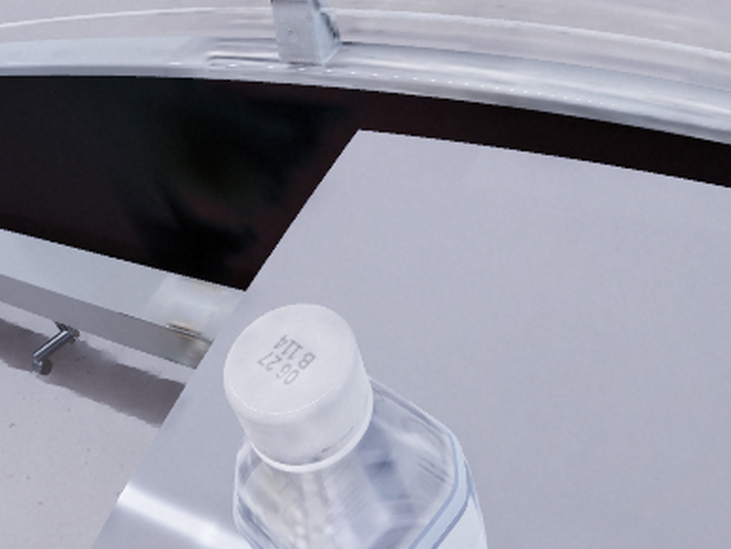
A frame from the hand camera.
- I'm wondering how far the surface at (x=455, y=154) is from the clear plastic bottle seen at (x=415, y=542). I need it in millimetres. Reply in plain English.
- From the clear plastic bottle seen at (x=415, y=542) to the surface at (x=455, y=154) it is 365 millimetres.
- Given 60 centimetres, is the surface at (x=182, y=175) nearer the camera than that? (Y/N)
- N.
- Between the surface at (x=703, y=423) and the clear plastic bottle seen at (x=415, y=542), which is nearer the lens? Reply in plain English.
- Of the surface at (x=703, y=423) and the clear plastic bottle seen at (x=415, y=542), the one nearer the lens is the clear plastic bottle seen at (x=415, y=542).
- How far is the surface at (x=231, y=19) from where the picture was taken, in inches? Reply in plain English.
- The surface at (x=231, y=19) is at a depth of 40 inches.
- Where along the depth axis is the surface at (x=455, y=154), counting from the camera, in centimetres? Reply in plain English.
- Looking through the camera, the surface at (x=455, y=154) is about 49 centimetres away.
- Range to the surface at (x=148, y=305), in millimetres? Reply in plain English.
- The estimated depth of the surface at (x=148, y=305) from the camera is 1098 millimetres.
